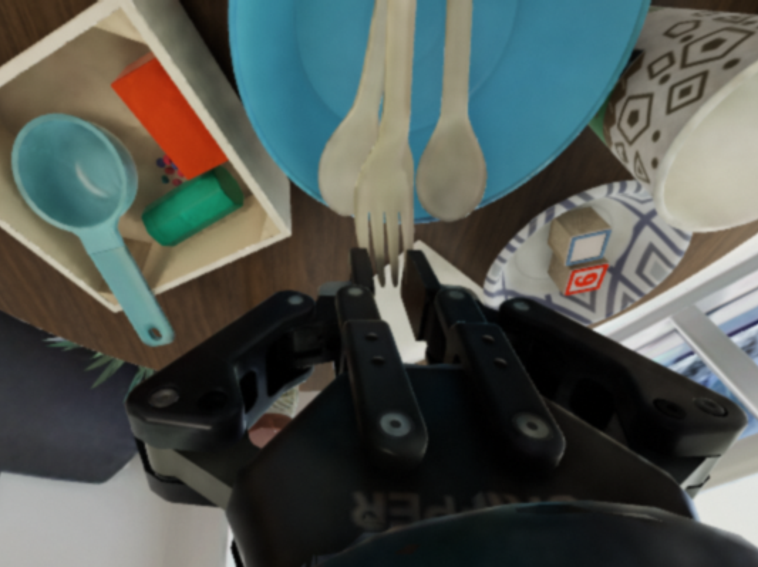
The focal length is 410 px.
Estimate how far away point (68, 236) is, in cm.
24.9
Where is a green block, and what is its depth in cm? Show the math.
Position in the image: (216, 182)
Endpoints: (148, 232), (235, 181)
Apparent size = sqrt((235 - 148)^2 + (232 - 181)^2) = 101 px
Real size ≈ 6.5 cm
Depth = focal length * real size / apparent size = 410 * 6.5 / 101 = 26.4 cm
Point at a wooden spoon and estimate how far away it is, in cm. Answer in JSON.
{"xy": [461, 158], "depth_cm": 22.5}
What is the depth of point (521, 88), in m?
0.225
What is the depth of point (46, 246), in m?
0.231
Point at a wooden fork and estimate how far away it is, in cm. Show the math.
Position in the image: (391, 148)
Endpoints: (383, 286), (386, 19)
Apparent size = sqrt((386 - 383)^2 + (286 - 19)^2) = 267 px
Real size ≈ 9.5 cm
Depth = focal length * real size / apparent size = 410 * 9.5 / 267 = 14.6 cm
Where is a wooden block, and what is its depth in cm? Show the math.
Position in the image: (572, 226)
Endpoints: (573, 210), (586, 261)
Apparent size = sqrt((586 - 573)^2 + (261 - 210)^2) = 53 px
Real size ≈ 4.1 cm
Depth = focal length * real size / apparent size = 410 * 4.1 / 53 = 31.7 cm
